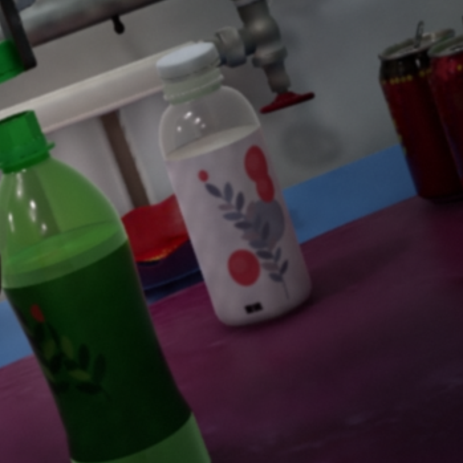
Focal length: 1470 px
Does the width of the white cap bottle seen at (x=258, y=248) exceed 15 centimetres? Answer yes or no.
No
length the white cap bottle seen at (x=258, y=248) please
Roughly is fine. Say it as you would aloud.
Sixteen centimetres
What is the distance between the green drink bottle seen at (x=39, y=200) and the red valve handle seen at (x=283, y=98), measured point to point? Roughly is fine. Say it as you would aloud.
Sixty-six centimetres
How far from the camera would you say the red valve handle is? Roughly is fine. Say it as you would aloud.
One hundred twenty-nine centimetres
